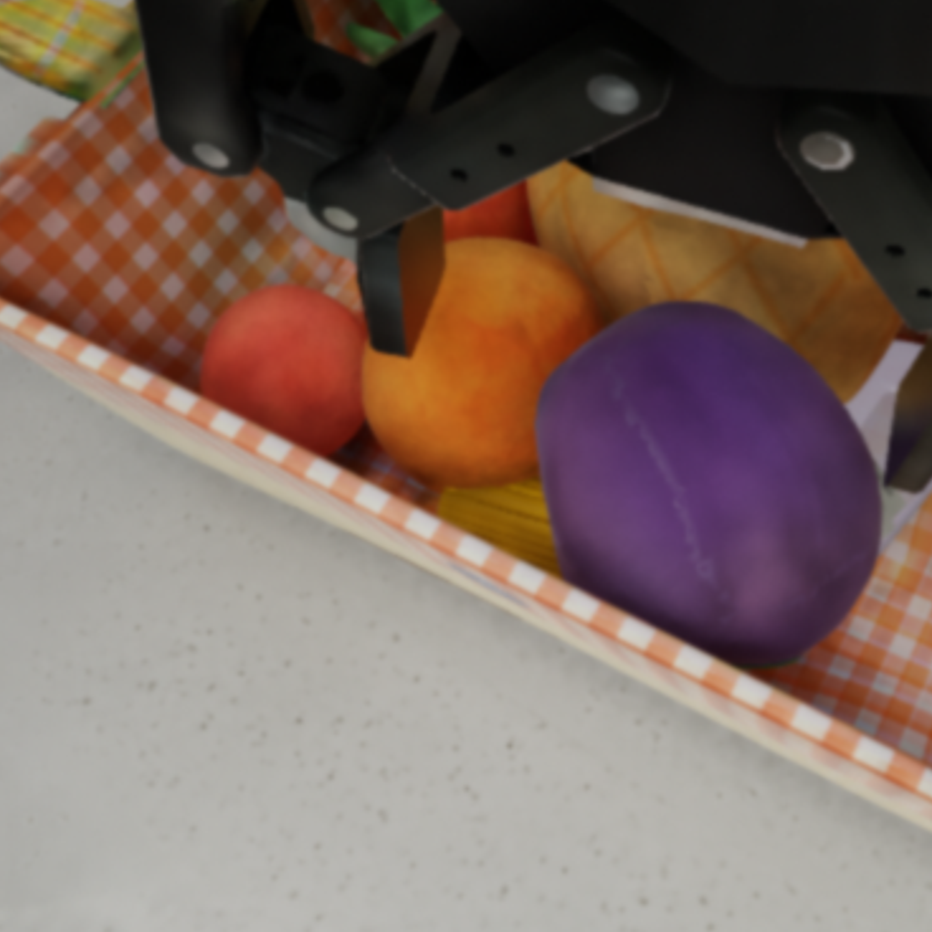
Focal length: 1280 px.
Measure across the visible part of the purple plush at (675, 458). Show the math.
Real size: about 7.4 cm
Endpoints: (541, 390), (876, 561)
Apparent size = sqrt((876 - 541)^2 + (561 - 390)^2) = 376 px
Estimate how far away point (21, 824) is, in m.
0.296
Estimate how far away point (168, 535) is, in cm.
33.1
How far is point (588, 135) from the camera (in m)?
0.150
